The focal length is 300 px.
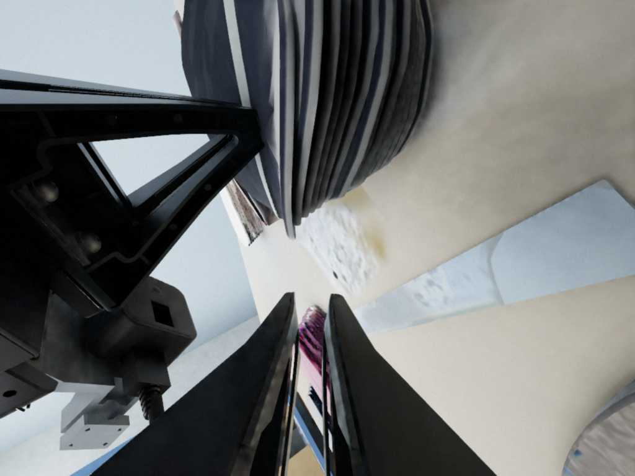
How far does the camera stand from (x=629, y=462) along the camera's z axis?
3.44 inches

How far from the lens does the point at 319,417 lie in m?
0.363

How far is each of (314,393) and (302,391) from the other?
50.0 cm

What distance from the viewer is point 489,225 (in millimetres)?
111

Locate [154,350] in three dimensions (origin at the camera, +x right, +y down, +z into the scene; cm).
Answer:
(-7.7, 5.3, 14.0)

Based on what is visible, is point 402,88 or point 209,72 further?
point 209,72

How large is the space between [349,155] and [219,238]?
196.6 centimetres

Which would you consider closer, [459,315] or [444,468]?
[444,468]

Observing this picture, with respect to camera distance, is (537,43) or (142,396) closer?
(537,43)

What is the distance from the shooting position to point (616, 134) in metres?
0.071

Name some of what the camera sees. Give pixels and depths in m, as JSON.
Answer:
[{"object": "steel ruler", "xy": [594, 233], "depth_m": 0.082}, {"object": "dark insole", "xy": [258, 24], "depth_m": 0.089}]

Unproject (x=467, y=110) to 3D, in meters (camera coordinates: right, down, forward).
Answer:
(0.050, -0.043, 0.100)

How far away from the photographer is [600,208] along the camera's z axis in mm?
79

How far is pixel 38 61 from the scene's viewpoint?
97.1 centimetres

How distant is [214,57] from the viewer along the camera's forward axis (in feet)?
0.389

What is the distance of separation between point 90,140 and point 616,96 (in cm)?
13.0

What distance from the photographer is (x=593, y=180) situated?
0.079 m

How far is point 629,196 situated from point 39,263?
15.5 centimetres
